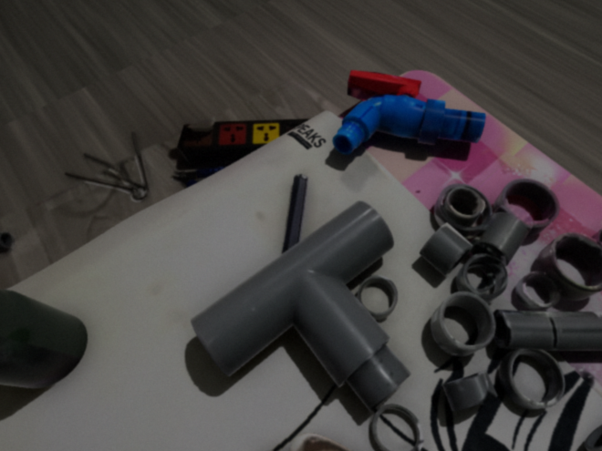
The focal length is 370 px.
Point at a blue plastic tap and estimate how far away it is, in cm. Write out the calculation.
Pixel: (399, 112)
Edge pixels: (350, 111), (480, 136)
Size in pixels = sqrt((480 - 350)^2 + (136 - 111)^2) = 132 px
Actual size ≈ 9.1 cm
Distance from the camera = focal length * actual size / size in pixels = 370 * 9.1 / 132 = 25.5 cm
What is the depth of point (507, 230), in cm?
21.3
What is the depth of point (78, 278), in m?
0.219
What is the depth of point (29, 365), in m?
0.168
